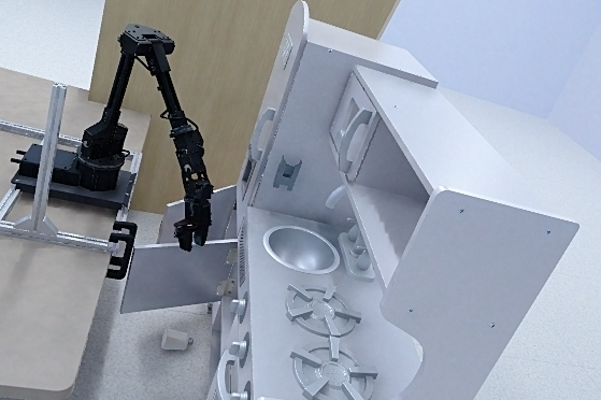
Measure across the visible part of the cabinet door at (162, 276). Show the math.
Real span ≈ 23.3 cm
Opposite edges: (126, 279), (229, 272)
Span in pixels = √((229 − 126)² + (279 − 272)²) = 103 px
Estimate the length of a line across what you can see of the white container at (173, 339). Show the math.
Real span ≈ 7.9 cm
Opposite edges: (162, 339), (193, 339)
Span in pixels = 193 − 162 = 31 px
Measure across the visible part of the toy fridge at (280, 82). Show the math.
Real span ≈ 53.1 cm
Opposite edges: (236, 223), (306, 2)
Span in pixels = √((306 − 236)² + (223 − 2)²) = 232 px
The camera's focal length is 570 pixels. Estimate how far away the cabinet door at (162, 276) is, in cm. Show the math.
Depth = focal length × real span / span in pixels = 570 × 23.3 / 103 = 128.9 cm
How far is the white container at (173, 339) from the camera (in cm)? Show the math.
Depth = focal length × real span / span in pixels = 570 × 7.9 / 31 = 145.3 cm
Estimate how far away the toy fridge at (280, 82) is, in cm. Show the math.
Depth = focal length × real span / span in pixels = 570 × 53.1 / 232 = 130.5 cm
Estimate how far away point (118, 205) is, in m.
1.23
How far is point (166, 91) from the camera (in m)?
1.11
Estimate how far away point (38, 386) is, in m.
0.81
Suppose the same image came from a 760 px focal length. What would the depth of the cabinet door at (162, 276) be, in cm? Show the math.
Depth = focal length × real span / span in pixels = 760 × 23.3 / 103 = 171.9 cm
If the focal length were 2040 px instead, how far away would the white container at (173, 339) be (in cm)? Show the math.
Depth = focal length × real span / span in pixels = 2040 × 7.9 / 31 = 519.9 cm
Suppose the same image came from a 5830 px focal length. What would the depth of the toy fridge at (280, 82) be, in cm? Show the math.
Depth = focal length × real span / span in pixels = 5830 × 53.1 / 232 = 1334.4 cm
